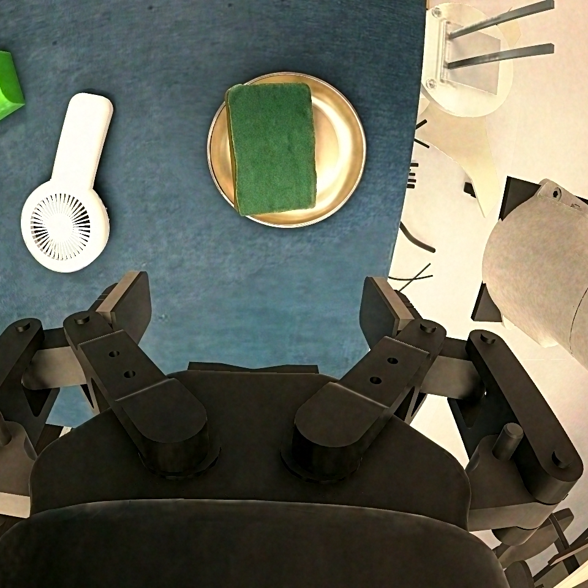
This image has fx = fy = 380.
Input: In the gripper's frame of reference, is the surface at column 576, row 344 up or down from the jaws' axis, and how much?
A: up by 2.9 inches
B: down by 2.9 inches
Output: B
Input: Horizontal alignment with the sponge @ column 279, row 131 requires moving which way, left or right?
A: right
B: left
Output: A
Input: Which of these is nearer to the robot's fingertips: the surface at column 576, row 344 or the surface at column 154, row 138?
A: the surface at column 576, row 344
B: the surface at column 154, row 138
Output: B
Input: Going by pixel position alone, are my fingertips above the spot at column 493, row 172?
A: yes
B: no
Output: B
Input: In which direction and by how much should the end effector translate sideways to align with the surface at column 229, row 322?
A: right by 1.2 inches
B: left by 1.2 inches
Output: B
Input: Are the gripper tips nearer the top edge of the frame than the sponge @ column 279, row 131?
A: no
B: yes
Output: A
